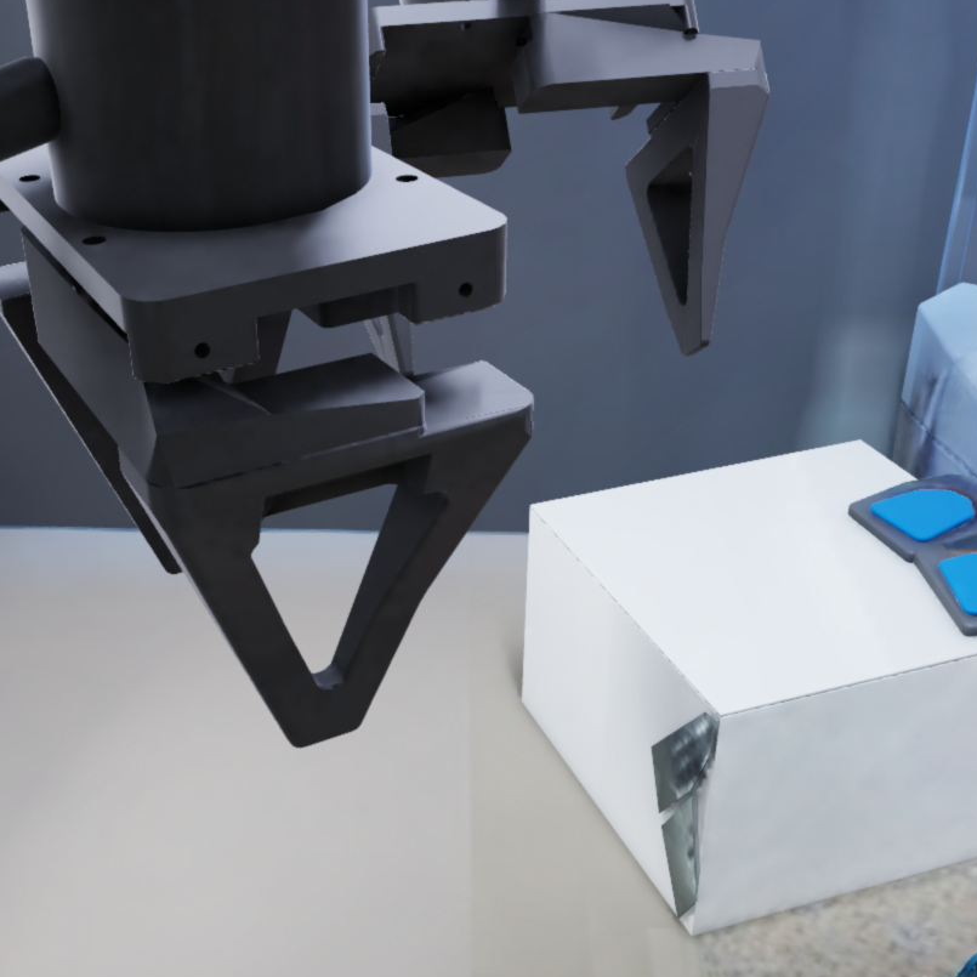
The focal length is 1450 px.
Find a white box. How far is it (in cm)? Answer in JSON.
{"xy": [823, 638], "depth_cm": 153.3}
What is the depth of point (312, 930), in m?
1.63
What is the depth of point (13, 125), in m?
0.23
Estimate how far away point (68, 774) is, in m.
1.88
